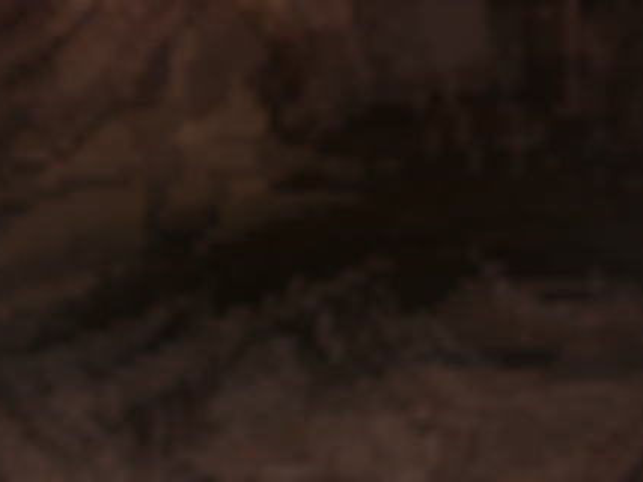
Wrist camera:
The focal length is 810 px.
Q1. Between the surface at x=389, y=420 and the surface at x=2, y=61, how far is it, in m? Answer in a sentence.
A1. Between the surface at x=2, y=61 and the surface at x=389, y=420, the distance is 0.050 m.

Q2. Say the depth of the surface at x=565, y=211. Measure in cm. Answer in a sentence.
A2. Along the camera's viewing axis, the surface at x=565, y=211 is 6.6 cm out.

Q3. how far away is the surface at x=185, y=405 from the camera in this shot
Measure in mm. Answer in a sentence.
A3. The camera is separated from the surface at x=185, y=405 by 76 mm.

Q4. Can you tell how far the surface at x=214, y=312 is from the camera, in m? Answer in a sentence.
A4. In this image, the depth of the surface at x=214, y=312 is roughly 0.070 m.

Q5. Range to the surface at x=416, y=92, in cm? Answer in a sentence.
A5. In camera coordinates, the surface at x=416, y=92 has a depth of 6.4 cm.

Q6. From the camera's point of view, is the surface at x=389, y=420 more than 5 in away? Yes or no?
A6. no

